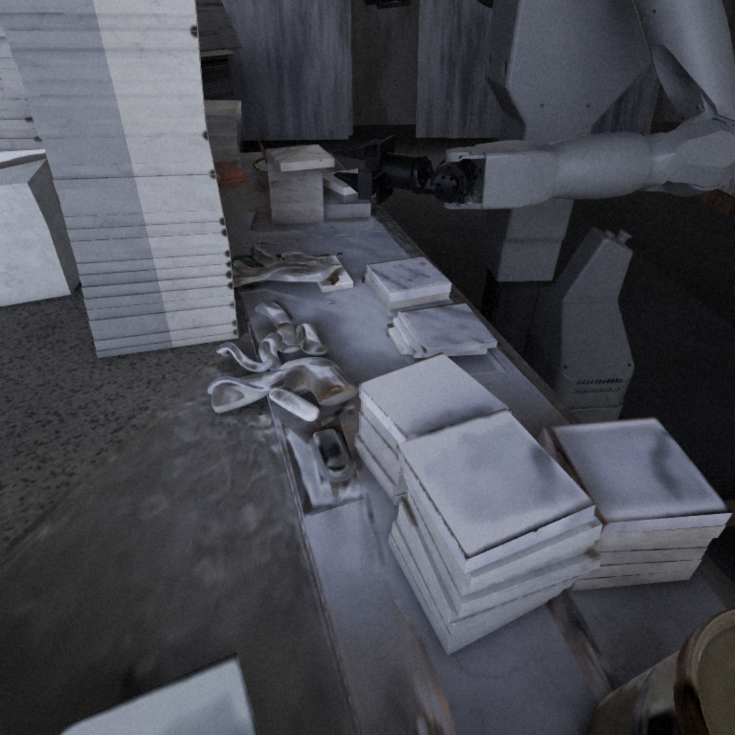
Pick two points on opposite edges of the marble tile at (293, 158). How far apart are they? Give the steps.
Real size ~ 11.2 cm
Endpoints: (270, 160), (331, 155)
Size in pixels = sqrt((331 - 270)**2 + (160 - 155)**2) = 61 px
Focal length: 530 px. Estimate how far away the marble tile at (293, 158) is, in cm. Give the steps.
Depth = focal length * real size / size in pixels = 530 * 11.2 / 61 = 97.3 cm
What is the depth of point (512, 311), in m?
1.50
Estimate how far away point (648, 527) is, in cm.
39.0
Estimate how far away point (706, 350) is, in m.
2.19
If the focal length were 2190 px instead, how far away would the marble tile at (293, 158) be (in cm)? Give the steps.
Depth = focal length * real size / size in pixels = 2190 * 11.2 / 61 = 402.1 cm
